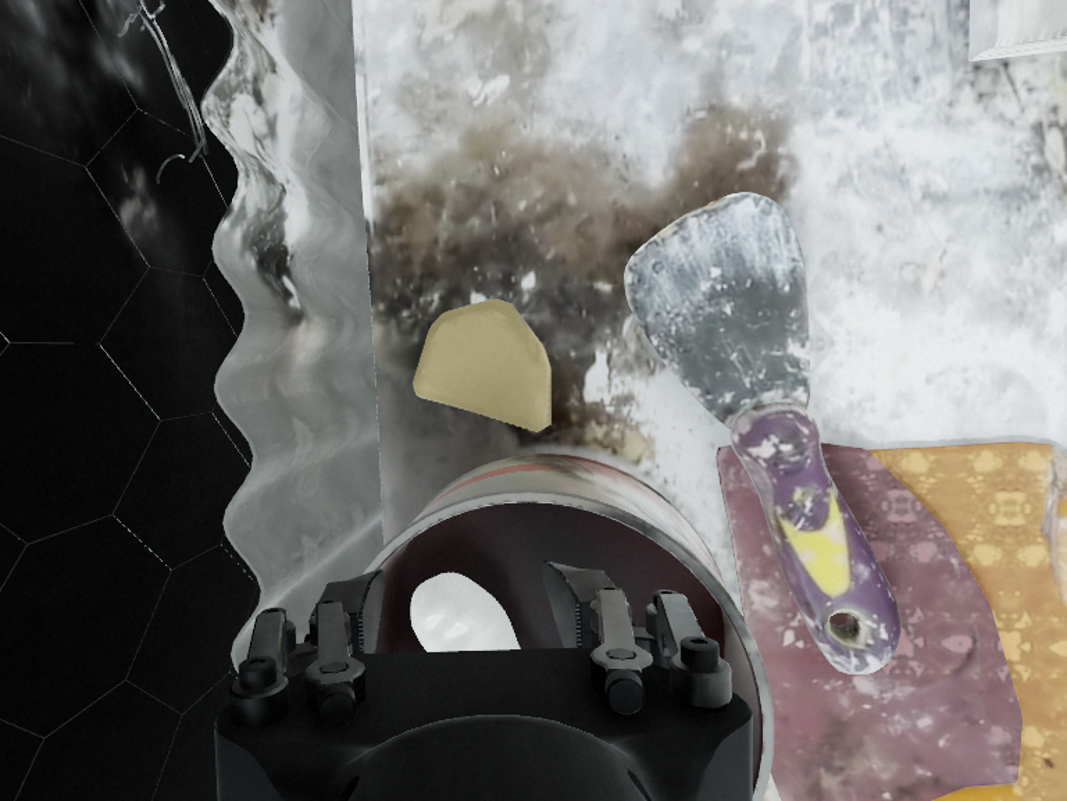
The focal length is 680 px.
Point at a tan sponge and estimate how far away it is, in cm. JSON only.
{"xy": [478, 344], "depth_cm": 29.3}
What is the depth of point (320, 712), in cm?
11.4
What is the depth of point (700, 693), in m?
0.11
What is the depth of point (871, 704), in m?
0.30
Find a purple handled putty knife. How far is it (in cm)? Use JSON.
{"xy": [742, 252], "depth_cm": 28.9}
